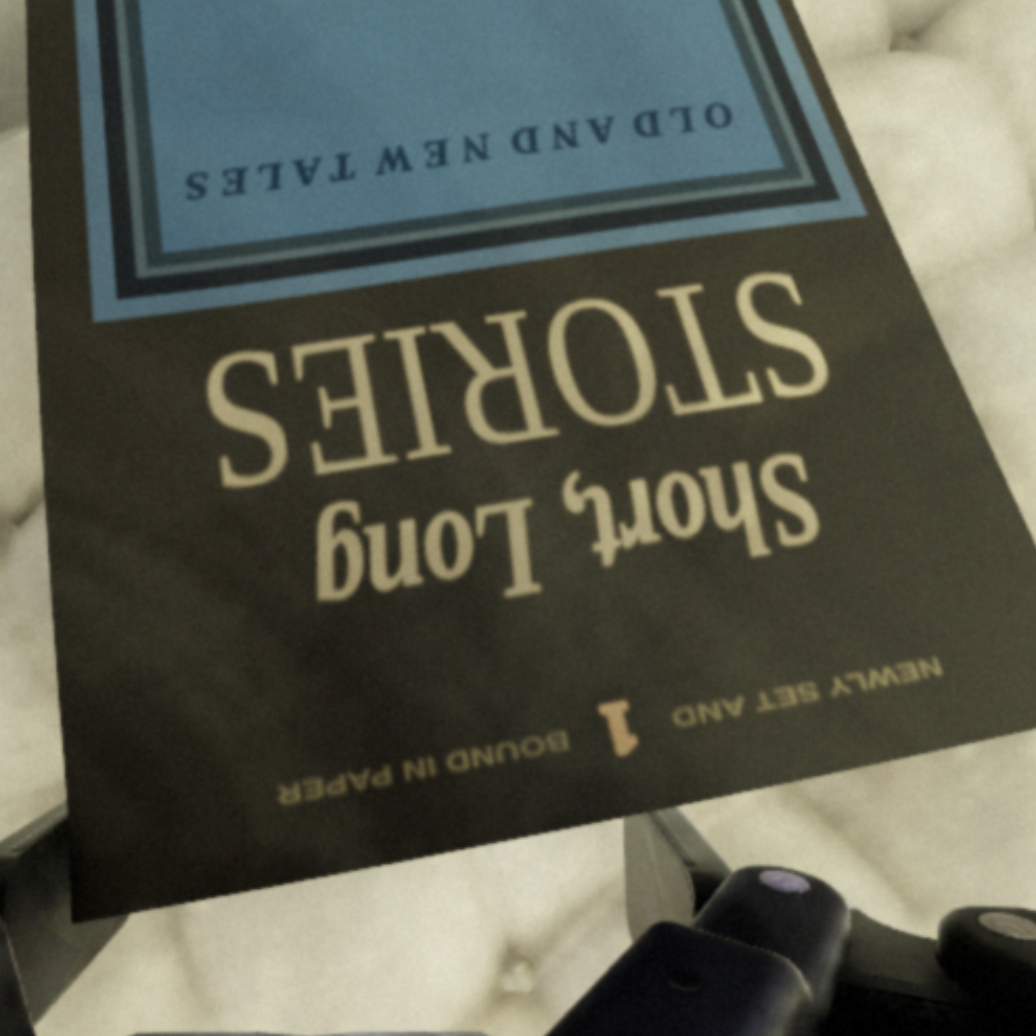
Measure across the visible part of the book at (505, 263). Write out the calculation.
Physical size ≈ 14.6 cm
Opposite edges: (37, 355), (876, 192)
Size in pixels = √((876 − 37)² + (355 − 192)²) = 855 px
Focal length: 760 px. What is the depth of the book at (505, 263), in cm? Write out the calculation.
Distance = focal length × physical size / size in pixels = 760 × 14.6 / 855 = 13.0 cm
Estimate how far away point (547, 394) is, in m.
0.12
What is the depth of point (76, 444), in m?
0.12
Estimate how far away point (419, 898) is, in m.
0.14
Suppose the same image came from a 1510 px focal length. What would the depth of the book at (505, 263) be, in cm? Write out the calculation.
Distance = focal length × physical size / size in pixels = 1510 × 14.6 / 855 = 25.8 cm
